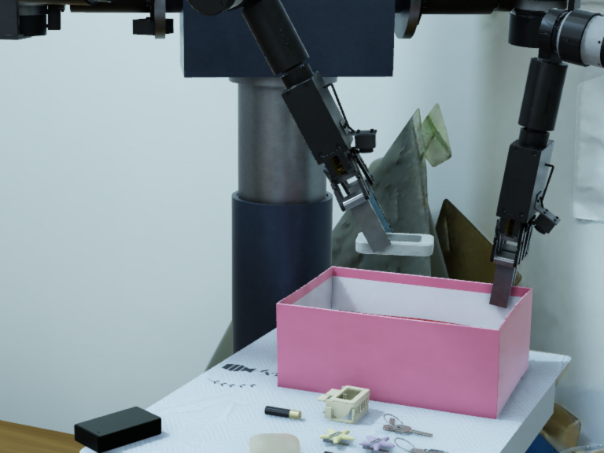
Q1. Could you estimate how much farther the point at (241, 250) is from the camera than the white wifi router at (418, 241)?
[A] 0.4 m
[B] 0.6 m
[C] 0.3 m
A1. [A]

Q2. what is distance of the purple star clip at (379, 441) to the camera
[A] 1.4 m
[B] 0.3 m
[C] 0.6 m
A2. [A]

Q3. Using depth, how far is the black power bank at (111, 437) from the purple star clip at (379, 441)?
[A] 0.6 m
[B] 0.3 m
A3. [B]

